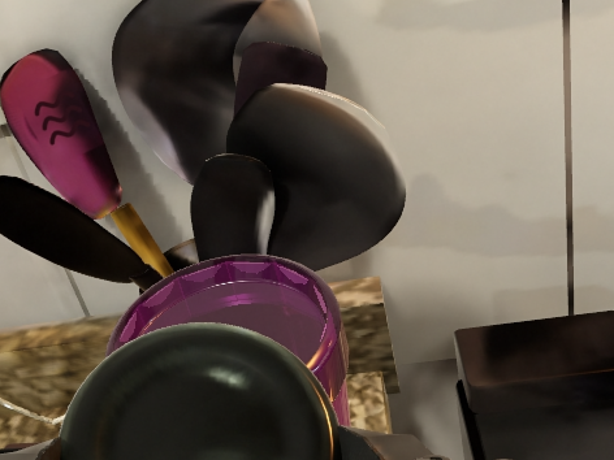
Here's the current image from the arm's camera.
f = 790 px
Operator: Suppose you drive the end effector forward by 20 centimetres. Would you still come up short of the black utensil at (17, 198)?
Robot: No
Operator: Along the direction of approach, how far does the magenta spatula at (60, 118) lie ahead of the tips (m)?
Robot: ~0.226 metres
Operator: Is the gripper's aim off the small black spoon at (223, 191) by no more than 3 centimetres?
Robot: No
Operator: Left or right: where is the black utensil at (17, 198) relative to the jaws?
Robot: Left
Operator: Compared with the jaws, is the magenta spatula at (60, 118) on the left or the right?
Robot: Left
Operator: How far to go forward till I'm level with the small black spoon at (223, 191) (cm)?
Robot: ~11.6 centimetres
